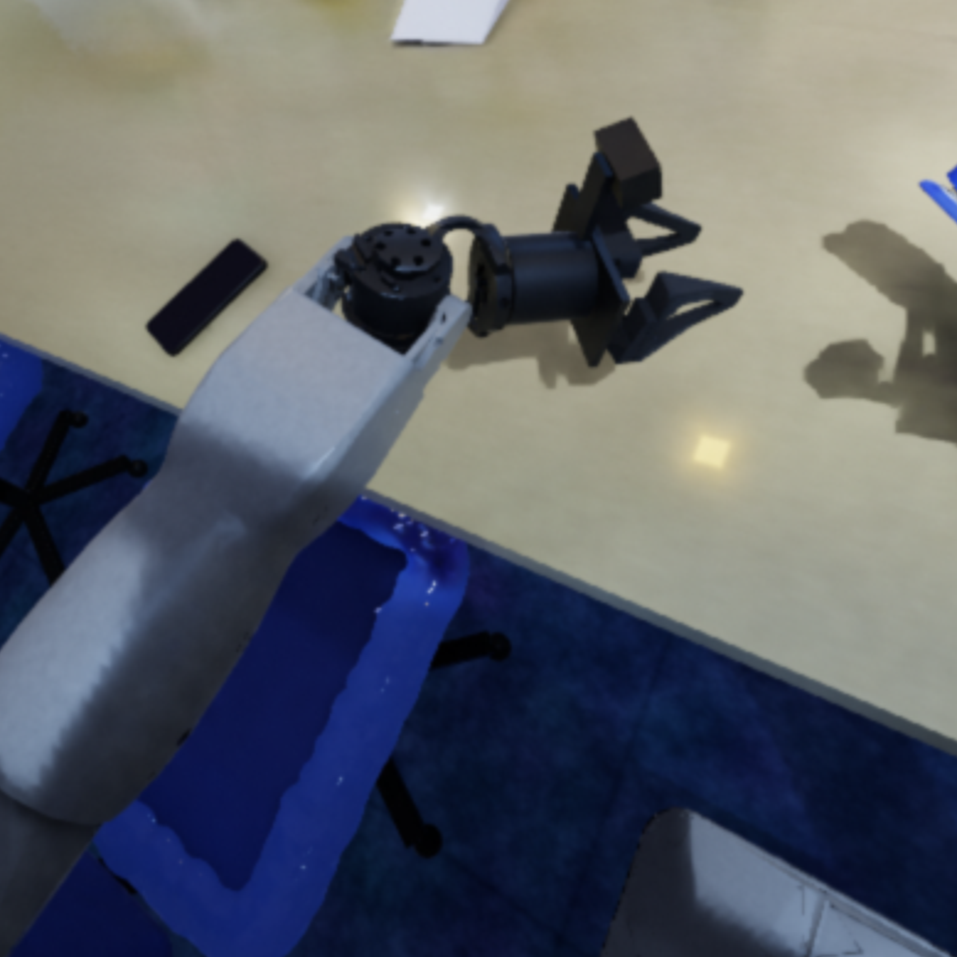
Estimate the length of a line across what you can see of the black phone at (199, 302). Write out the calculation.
Actual size ≈ 15.4 cm
Opposite edges: (157, 343), (253, 251)
Size in pixels = √((253 − 157)² + (343 − 251)²) = 133 px
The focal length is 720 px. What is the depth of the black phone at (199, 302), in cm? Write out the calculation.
Depth = focal length × actual size ÷ size in pixels = 720 × 15.4 ÷ 133 = 83.4 cm
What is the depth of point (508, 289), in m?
0.428
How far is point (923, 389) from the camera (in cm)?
50.8
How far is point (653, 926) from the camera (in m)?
0.816
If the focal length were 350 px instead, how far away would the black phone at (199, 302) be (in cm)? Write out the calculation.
Depth = focal length × actual size ÷ size in pixels = 350 × 15.4 ÷ 133 = 40.5 cm
